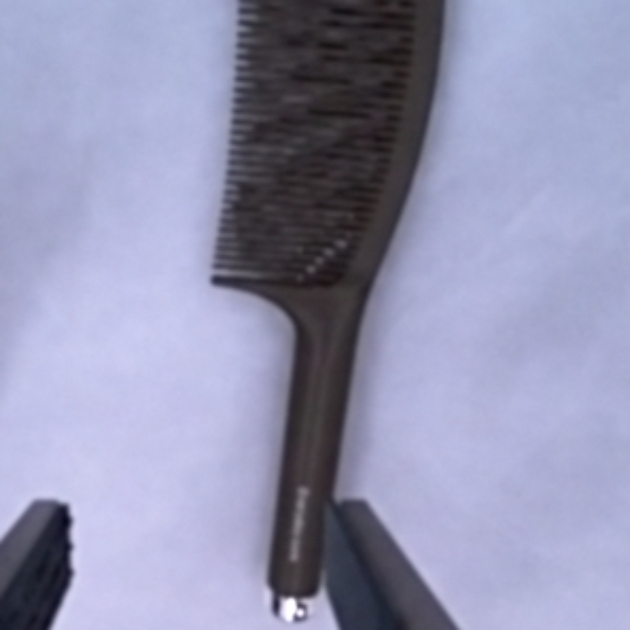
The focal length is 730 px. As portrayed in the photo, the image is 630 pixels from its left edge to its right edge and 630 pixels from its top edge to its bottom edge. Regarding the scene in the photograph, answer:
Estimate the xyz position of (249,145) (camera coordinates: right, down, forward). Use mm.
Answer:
(-18, -44, 198)

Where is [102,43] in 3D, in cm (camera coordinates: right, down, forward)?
(-5.7, -7.1, 19.6)

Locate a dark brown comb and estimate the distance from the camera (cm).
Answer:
(325,380), 21.1 cm

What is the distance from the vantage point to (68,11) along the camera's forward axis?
192 millimetres

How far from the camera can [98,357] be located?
0.741ft

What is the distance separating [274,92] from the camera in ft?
0.639

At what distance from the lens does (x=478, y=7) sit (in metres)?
0.199

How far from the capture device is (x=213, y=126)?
0.204 metres

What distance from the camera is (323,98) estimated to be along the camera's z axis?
0.196m

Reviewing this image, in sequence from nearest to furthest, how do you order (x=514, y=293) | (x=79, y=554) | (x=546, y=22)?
(x=546, y=22)
(x=514, y=293)
(x=79, y=554)

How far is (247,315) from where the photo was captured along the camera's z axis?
8.79 inches

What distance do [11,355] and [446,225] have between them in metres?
0.139

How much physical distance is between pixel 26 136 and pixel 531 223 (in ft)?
0.470

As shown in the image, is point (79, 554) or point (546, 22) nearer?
point (546, 22)

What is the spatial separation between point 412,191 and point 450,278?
2.8cm

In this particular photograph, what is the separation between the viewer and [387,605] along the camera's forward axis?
107 mm

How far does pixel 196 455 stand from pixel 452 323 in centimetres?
9.2
